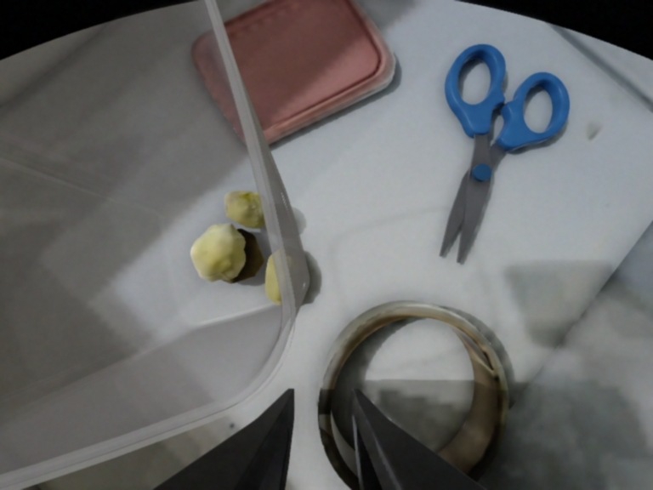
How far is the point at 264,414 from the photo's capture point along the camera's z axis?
0.07m

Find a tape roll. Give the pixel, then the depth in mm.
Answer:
(491, 384), 106 mm

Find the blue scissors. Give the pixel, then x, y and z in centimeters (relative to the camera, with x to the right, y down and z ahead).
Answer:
(473,192), at (8.3, -3.0, 12.5)

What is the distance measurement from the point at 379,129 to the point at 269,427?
0.15 meters

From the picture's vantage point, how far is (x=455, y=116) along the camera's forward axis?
135 millimetres

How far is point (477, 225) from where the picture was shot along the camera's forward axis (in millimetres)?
128

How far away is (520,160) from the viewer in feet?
0.44

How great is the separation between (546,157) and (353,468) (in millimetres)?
200

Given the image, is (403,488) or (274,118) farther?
(274,118)

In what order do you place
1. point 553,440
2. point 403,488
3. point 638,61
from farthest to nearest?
point 638,61, point 553,440, point 403,488

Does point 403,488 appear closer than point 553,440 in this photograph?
Yes

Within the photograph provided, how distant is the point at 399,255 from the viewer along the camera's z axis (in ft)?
0.41

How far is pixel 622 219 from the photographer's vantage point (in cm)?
13.1

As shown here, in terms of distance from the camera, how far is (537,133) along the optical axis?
0.13 metres

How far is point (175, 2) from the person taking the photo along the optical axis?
0.01 m

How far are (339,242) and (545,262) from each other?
0.393 ft

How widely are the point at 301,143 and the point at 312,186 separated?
2.7cm

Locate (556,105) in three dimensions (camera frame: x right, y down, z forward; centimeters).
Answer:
(14.0, -8.5, 13.4)

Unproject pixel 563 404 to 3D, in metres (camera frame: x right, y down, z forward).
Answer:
(0.110, 0.074, 0.102)
